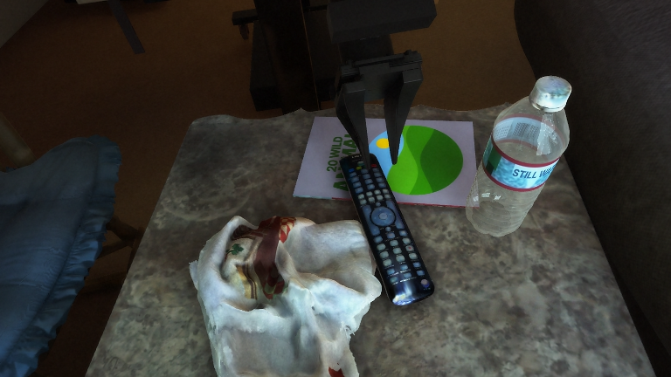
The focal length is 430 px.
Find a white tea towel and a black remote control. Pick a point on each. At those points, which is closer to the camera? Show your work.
White tea towel: pixel (277, 303), depth ≈ 40.4 cm
Black remote control: pixel (396, 236), depth ≈ 46.1 cm
Comparison: 40.4 < 46.1
Answer: white tea towel
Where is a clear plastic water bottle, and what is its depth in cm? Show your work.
Pixel: (523, 131)
Edge pixels: (483, 156), (546, 179)
Size in the image = √((546 - 483)² + (179 - 156)²) = 67 px
Actual size ≈ 6.0 cm
Depth = focal length · actual size / size in the image = 430 · 6.0 / 67 = 38.5 cm
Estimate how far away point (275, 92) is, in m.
1.336
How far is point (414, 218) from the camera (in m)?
0.505
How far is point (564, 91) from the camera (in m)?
0.334
